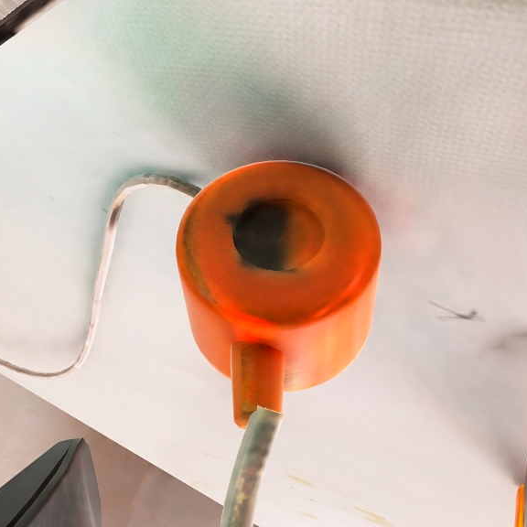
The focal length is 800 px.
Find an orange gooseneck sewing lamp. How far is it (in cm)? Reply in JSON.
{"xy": [245, 260], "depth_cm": 14.6}
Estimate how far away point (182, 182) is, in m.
0.188
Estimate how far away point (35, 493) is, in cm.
8.0
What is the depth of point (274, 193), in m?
0.155
